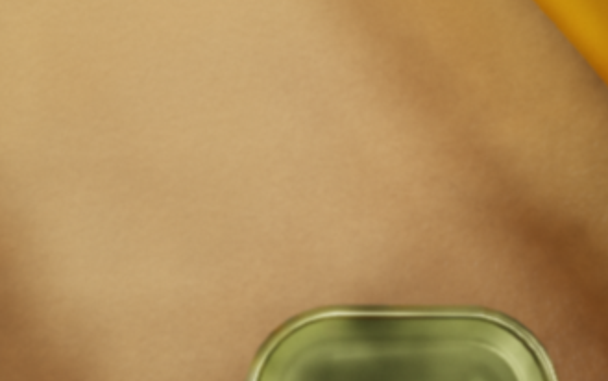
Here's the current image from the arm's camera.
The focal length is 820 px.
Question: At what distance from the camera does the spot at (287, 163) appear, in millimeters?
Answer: 238 millimeters

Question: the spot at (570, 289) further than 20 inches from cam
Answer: no

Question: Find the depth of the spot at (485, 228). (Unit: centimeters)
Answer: 22.6 centimeters

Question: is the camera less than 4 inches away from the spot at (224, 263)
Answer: no

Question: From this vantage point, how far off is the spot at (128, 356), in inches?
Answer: 8.8 inches

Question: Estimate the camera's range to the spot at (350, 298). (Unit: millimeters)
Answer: 223 millimeters

